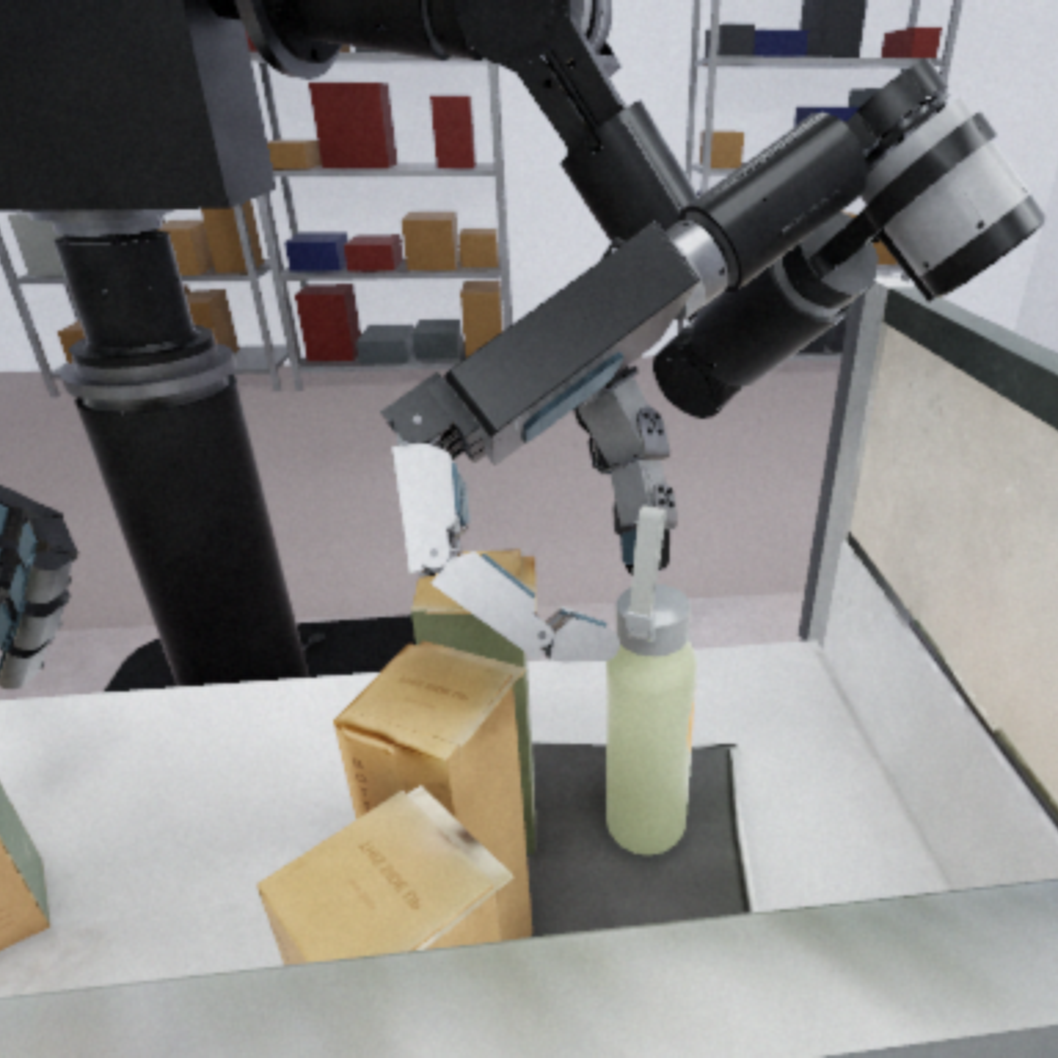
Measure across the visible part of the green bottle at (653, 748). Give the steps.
Real span ≈ 5.5 cm
Edge pixels: (606, 748), (690, 748)
Span in pixels = 690 - 606 = 84 px
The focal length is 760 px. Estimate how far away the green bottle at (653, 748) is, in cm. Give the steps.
Depth = focal length * real span / span in pixels = 760 * 5.5 / 84 = 49.8 cm
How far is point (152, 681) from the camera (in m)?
1.215
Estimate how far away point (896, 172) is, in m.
0.397
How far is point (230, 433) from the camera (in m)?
0.841
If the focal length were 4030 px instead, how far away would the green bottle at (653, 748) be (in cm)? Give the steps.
Depth = focal length * real span / span in pixels = 4030 * 5.5 / 84 = 263.9 cm
